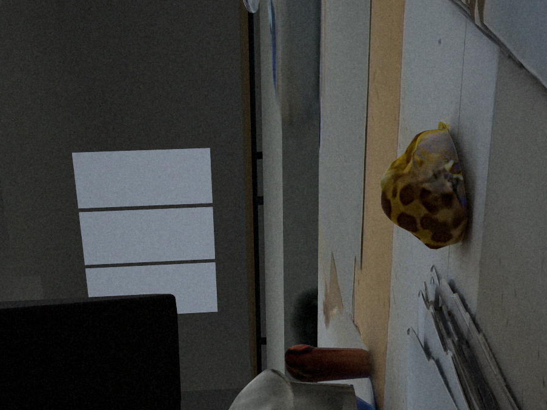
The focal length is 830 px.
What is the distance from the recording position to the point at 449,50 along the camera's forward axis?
653 mm

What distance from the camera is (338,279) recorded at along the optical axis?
1.38 m

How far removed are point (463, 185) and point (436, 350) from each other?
0.13 metres

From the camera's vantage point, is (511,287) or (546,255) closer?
(546,255)

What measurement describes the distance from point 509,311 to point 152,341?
491 millimetres

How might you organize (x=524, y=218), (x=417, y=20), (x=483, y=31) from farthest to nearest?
(x=417, y=20), (x=483, y=31), (x=524, y=218)

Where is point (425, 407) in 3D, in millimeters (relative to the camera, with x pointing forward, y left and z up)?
(646, -118, -157)

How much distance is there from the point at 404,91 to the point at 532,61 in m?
0.36

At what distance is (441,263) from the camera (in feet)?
2.31

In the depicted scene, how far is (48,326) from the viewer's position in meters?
0.05

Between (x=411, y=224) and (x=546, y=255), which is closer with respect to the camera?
(x=546, y=255)

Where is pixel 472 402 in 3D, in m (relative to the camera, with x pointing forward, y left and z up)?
(0.553, -0.133, -0.132)

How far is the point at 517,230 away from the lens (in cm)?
51.1

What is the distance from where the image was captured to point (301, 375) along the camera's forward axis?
3.452 ft

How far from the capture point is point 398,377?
2.988 ft

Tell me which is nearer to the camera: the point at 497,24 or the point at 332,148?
the point at 497,24

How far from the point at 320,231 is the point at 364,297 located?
1.647 feet

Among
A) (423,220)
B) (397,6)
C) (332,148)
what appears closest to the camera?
(423,220)

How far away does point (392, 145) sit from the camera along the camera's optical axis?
89.1 cm

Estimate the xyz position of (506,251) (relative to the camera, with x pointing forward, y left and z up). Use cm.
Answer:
(53.2, -15.0, -3.0)

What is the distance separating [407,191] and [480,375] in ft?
0.47

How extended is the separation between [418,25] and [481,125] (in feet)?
0.66

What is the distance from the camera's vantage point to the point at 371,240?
104.7 cm
